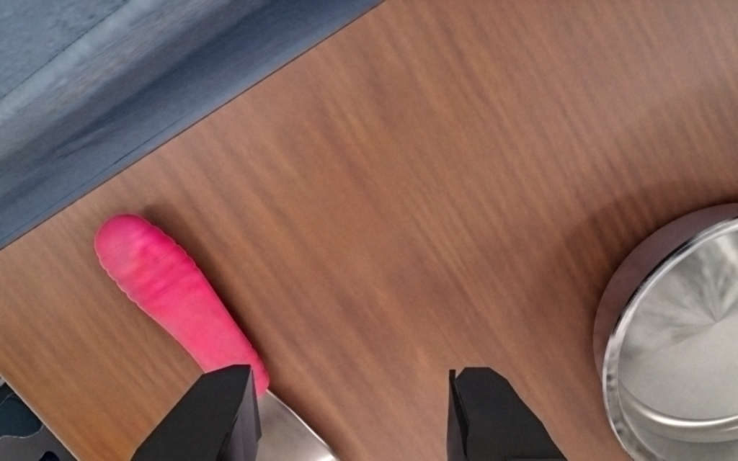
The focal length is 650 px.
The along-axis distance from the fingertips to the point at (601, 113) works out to 71 mm.
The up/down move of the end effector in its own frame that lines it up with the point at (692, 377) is 38 mm down.
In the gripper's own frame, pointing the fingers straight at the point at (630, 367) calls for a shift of 96 mm right and 34 mm down.
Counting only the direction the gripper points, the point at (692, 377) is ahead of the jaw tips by 62 mm.
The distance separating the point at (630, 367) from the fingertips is 119 mm.
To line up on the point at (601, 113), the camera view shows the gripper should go up.
